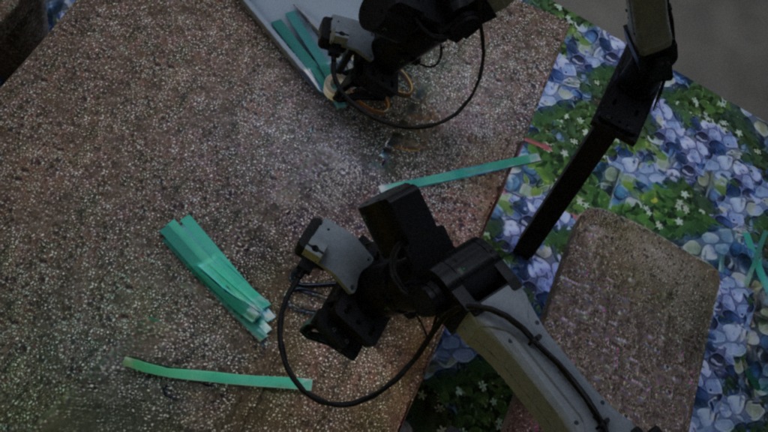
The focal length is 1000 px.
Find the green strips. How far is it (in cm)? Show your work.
Position in the image: (220, 289)
Edge pixels: (161, 228), (255, 320)
Apparent size = sqrt((255 - 161)^2 + (320 - 228)^2) = 132 px
Actual size ≈ 19.0 cm
Distance = focal length * actual size / apparent size = 1000 * 19.0 / 132 = 143.9 cm
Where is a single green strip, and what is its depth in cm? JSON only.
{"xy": [237, 381], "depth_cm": 130.0}
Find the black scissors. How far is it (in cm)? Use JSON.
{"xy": [306, 291], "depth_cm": 138.1}
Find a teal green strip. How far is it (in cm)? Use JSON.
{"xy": [444, 175], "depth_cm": 153.1}
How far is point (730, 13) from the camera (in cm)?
272.2
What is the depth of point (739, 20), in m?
2.718
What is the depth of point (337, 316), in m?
1.043
